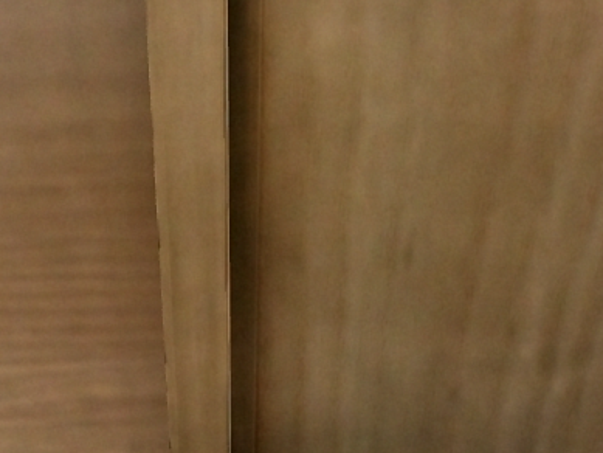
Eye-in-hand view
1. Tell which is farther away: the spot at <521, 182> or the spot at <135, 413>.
the spot at <135, 413>
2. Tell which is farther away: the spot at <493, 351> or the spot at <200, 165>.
the spot at <493, 351>
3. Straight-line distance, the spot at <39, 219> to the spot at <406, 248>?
6.3 cm
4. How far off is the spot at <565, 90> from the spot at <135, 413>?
9.3 cm
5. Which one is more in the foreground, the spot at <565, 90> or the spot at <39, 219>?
the spot at <565, 90>
